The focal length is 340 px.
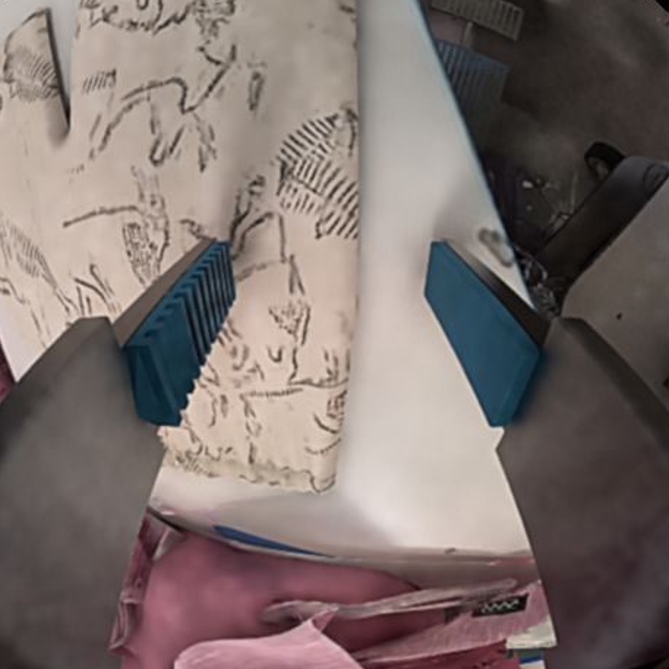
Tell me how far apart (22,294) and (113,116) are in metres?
0.105

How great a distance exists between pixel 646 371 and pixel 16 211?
82.2 cm

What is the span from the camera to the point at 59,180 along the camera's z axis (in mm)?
81

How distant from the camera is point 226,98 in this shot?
68mm

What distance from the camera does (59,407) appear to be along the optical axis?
0.026 m

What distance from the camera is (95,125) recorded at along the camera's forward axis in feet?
0.237

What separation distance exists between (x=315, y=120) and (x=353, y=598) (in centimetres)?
27.4

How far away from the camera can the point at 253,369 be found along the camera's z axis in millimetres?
114

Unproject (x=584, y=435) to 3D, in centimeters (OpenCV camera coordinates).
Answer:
(2.9, 1.1, 3.0)

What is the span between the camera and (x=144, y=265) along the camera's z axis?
0.098m

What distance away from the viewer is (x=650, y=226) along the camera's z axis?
33.6cm

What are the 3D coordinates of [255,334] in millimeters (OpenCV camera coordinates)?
(-25, 0, 106)

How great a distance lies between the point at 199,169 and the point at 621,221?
71.7cm

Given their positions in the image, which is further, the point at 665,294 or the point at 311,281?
the point at 665,294

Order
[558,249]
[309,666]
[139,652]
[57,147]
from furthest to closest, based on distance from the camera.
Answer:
[558,249], [139,652], [309,666], [57,147]

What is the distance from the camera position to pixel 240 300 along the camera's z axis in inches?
3.94

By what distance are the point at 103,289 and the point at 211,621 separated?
0.214 m

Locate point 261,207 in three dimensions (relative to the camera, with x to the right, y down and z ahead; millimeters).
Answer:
(-19, -34, 84)

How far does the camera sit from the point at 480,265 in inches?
2.63

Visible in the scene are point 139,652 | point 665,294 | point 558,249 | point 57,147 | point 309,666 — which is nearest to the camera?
point 57,147

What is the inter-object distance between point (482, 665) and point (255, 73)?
322mm

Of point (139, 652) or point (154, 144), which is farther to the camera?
point (139, 652)

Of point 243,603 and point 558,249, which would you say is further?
point 558,249
